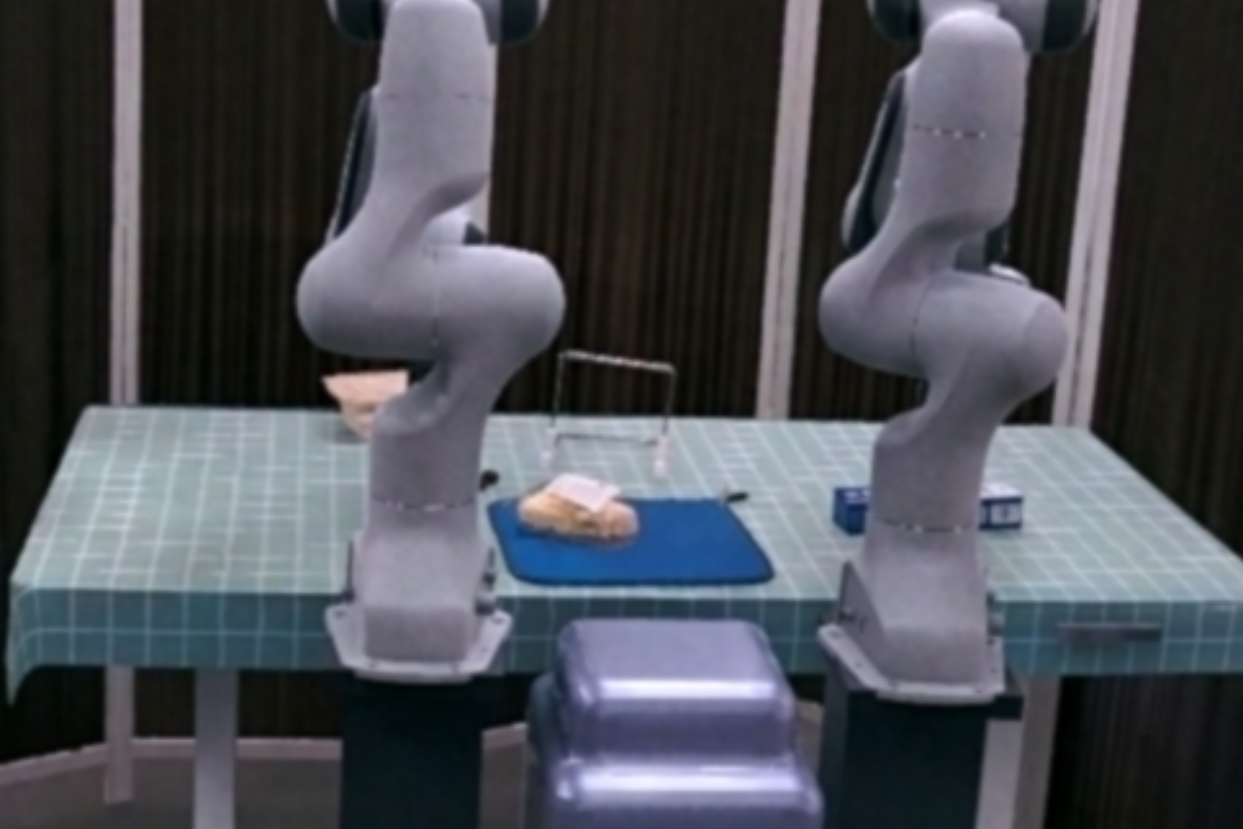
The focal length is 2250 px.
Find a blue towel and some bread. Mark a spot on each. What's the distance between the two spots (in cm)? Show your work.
Blue towel: pixel (712, 529), depth ~ 263.8 cm
Bread: pixel (604, 504), depth ~ 257.3 cm
Difference across the image ~ 13.3 cm
Depth difference = 263.8 - 257.3 = 6.5 cm
Straight-line distance = sqrt(difference across the image**2 + depth difference**2) = sqrt(13.3**2 + 6.5**2) = 14.8 cm
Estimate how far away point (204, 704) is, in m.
2.749
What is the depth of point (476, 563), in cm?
219.9
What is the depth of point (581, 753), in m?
2.113
